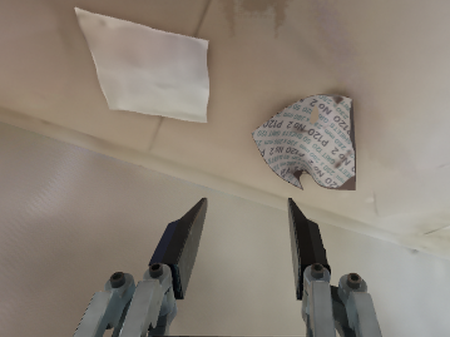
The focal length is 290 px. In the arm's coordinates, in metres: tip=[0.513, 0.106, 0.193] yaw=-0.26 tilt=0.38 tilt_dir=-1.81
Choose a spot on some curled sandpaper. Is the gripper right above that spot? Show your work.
Curled sandpaper: pixel (295, 144)
Where the gripper would land: (252, 93)
Offset right in the image ≈ 0.041 m
Offset up in the image ≈ -0.058 m
Image right, in the arm's axes = (cos(yaw), sin(yaw)) = (cos(-0.26), sin(-0.26)) = (0.966, -0.257)
Image up, in the arm's axes = (-sin(yaw), cos(yaw)) = (0.257, 0.966)
Move = offset right × image right + offset up × image up = 0.041 × (0.966, -0.257) + (-0.058) × (0.257, 0.966) = (0.025, -0.067) m
Target = tip + move = (0.513, 0.106) + (0.025, -0.067) = (0.538, 0.039) m
Length of the move = √(0.025² + (-0.067)²) = 0.072 m
Lined up (within 0.02 m)? 0.072 ≥ 0.02, so no
